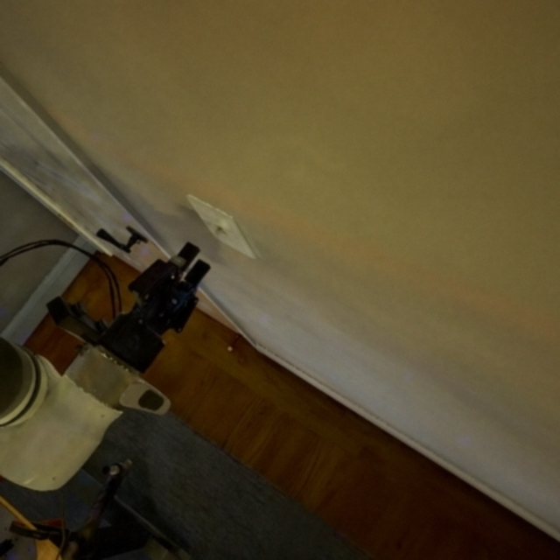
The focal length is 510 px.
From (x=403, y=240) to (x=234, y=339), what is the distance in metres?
1.711

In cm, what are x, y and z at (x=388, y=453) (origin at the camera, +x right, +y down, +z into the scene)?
(38.4, 61.7, 181.4)

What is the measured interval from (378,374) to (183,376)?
4.008 feet

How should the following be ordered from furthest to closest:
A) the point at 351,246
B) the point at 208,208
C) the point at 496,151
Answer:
the point at 208,208 → the point at 351,246 → the point at 496,151

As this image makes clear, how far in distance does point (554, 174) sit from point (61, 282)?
2.318m

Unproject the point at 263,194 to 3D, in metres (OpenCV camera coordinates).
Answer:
(-0.017, -0.088, 0.524)

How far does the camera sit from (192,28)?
0.336 metres

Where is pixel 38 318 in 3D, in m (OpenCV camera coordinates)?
(-1.075, 0.169, 2.270)

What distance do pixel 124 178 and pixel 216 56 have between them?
52.7 cm

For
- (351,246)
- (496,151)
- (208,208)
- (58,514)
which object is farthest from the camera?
(58,514)

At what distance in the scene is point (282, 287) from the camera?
84.9 cm

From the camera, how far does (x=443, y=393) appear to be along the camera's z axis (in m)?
0.834

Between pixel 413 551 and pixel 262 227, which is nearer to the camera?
pixel 262 227

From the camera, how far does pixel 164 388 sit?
2.069 metres

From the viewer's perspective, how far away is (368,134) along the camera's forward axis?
0.323 meters

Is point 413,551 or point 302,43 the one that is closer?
point 302,43

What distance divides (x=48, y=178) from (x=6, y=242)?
0.749m

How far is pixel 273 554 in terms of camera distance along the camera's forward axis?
1760 millimetres

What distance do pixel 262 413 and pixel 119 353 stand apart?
4.569 feet

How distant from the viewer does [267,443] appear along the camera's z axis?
190.9 centimetres

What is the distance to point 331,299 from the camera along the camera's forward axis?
28.83 inches

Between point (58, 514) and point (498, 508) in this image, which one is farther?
point (58, 514)

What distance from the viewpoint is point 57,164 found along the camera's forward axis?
1.078 m
